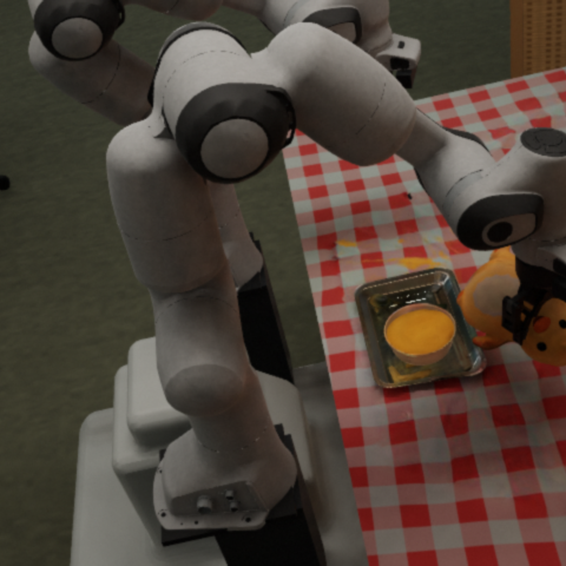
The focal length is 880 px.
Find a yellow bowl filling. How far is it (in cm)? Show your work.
Pixel: (434, 343)
Opposite edges: (387, 331), (453, 331)
Span in pixels = 453 - 387 = 66 px
Real span ≈ 10.9 cm
Depth = focal length · real span / span in pixels = 880 · 10.9 / 66 = 145.3 cm
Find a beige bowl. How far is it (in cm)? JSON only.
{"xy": [422, 357], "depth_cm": 141.0}
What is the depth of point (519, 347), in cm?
145.5
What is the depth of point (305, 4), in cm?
137.7
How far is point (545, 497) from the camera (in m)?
1.248
